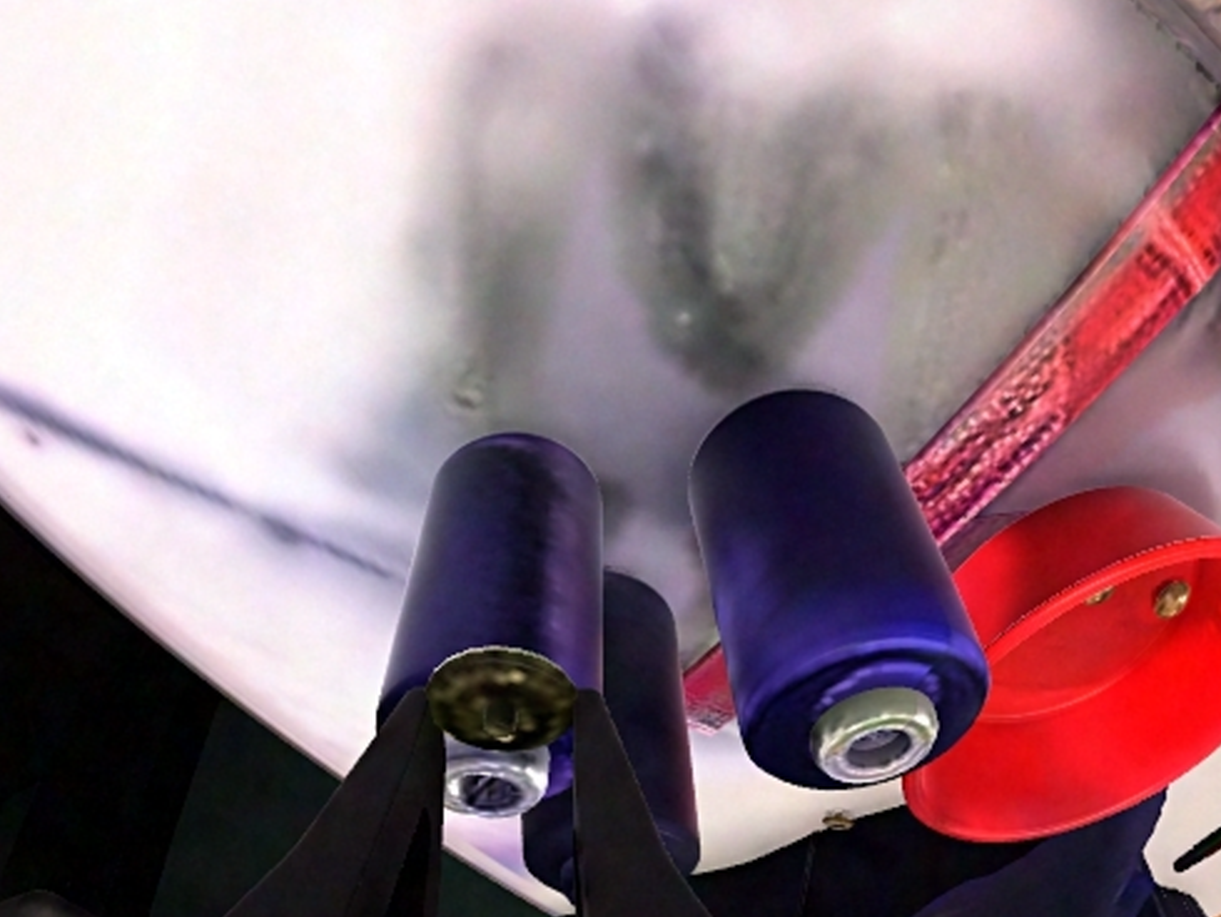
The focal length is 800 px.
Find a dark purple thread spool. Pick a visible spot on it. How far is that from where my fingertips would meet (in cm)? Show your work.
Where the fingertips would meet: at (506, 716), depth ≈ 10.3 cm
Dark purple thread spool: at (798, 599), depth ≈ 14.8 cm
Ahead = object depth − fingertip depth = 14.8 − 10.3 = 4.5 cm
Right of the fingertips ≈ 5.2 cm
Down from the fingertips ≈ -1.3 cm
Distance = √(ahead² + right² + down²) = √(4.5² + 5.2² + (-1.3)²) = 7.0 cm
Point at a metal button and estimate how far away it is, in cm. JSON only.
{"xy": [474, 711], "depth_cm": 9.5}
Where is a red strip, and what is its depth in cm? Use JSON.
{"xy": [1147, 250], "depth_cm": 16.1}
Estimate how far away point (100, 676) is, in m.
0.621
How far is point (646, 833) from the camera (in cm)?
7.0
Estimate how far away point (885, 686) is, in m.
0.141
